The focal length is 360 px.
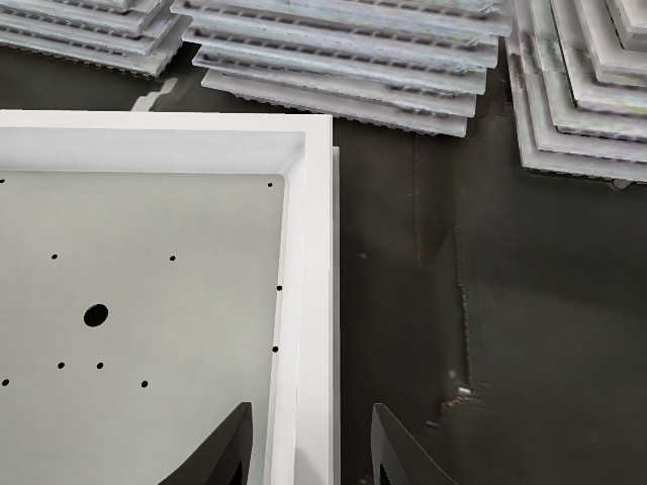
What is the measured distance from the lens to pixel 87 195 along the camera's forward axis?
0.179m

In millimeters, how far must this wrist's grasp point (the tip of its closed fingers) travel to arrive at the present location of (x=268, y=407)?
38

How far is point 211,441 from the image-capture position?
7.9cm

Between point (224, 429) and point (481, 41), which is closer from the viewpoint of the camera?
point (224, 429)

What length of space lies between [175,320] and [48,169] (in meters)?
0.114

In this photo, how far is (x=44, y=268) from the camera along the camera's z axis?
0.161m

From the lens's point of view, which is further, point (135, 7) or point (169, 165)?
point (135, 7)

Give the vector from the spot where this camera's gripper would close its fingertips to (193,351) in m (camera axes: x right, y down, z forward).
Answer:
(-0.050, -0.008, 0.041)

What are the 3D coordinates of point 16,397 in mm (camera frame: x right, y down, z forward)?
(-117, 59, 137)

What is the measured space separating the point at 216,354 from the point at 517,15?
0.334 m

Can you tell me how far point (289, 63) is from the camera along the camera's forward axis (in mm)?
250

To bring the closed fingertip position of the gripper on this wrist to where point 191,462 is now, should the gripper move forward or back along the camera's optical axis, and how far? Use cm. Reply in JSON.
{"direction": "back", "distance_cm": 3.4}

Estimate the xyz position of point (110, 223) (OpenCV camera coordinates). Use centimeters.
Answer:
(-10.2, -0.9, 17.2)

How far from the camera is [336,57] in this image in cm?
23.0

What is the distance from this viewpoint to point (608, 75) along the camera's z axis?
0.190m

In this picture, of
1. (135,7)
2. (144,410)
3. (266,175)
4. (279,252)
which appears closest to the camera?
(144,410)

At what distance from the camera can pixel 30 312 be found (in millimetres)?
152

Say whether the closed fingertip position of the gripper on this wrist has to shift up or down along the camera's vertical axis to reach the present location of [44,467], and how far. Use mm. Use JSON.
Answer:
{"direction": "down", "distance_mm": 28}

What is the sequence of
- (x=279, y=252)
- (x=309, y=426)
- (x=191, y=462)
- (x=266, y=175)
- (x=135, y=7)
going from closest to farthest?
(x=191, y=462), (x=309, y=426), (x=279, y=252), (x=266, y=175), (x=135, y=7)

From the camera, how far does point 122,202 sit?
178mm

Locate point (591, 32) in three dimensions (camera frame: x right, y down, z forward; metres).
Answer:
(0.139, -0.109, 0.185)

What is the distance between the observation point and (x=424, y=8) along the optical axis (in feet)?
0.631

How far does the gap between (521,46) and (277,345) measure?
28.2 cm

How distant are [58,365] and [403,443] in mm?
139

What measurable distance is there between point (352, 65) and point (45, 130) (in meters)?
0.173

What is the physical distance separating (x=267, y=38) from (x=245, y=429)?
23.8 centimetres

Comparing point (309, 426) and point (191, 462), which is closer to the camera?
point (191, 462)
